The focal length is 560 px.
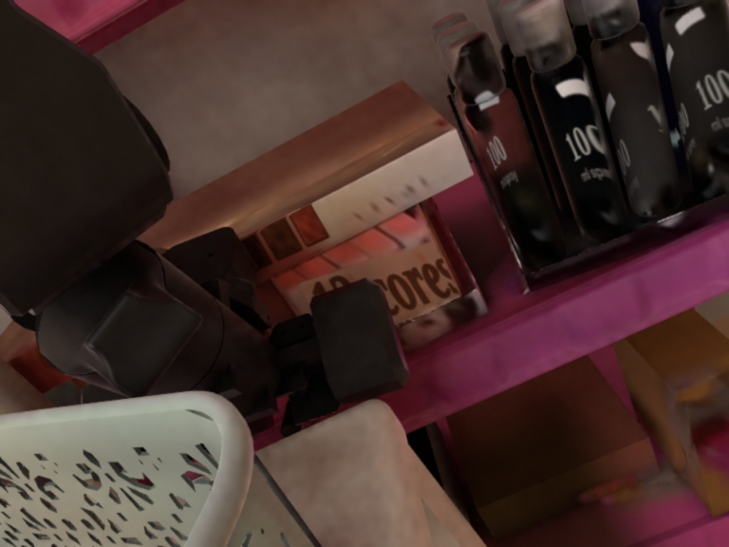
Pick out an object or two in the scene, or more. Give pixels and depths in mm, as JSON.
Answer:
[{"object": "black spray bottle", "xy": [627, 62], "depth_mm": 328}]

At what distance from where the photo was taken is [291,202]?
0.362 meters

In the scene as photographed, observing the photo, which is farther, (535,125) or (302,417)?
(535,125)

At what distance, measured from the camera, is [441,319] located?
0.386 meters

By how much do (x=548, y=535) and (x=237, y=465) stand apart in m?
0.549

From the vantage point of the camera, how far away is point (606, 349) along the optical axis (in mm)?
716

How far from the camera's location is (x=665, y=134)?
0.355 meters

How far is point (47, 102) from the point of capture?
0.148m

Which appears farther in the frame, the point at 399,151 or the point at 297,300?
the point at 297,300

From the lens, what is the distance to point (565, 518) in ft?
1.872

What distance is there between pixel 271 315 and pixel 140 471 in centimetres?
24.0

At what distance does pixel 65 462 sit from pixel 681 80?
0.371 m

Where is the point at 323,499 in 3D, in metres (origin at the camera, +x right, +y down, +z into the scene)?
(-0.018, 0.099, 0.246)

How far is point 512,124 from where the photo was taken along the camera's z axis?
0.339 metres

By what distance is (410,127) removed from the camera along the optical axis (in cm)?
37.2

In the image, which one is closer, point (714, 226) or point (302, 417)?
point (302, 417)

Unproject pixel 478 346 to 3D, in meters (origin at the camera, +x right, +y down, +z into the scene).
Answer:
(0.077, 0.049, 0.375)

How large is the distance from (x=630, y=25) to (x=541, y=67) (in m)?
0.053
